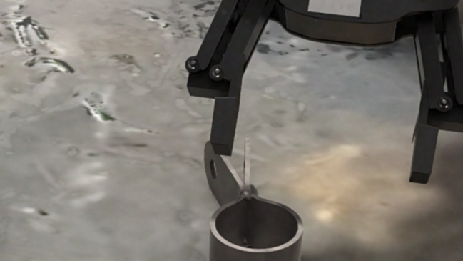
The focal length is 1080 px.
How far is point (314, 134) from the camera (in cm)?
53.5
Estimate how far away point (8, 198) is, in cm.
48.0
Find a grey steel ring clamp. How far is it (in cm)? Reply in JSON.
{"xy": [267, 237], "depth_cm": 44.9}
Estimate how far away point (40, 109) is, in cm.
54.4
